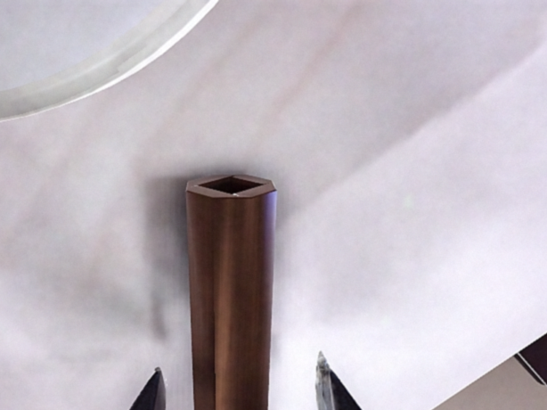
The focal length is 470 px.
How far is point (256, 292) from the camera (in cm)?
10.9
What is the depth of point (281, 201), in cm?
12.1
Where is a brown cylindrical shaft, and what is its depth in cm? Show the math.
Location: (233, 385)
Edges: (191, 341), (270, 341)
Size in the image = 270 − 191 = 79 px
Real size ≈ 2.0 cm
Distance = focal length × real size ÷ size in the image = 470 × 2.0 ÷ 79 = 11.9 cm
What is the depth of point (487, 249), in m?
0.127
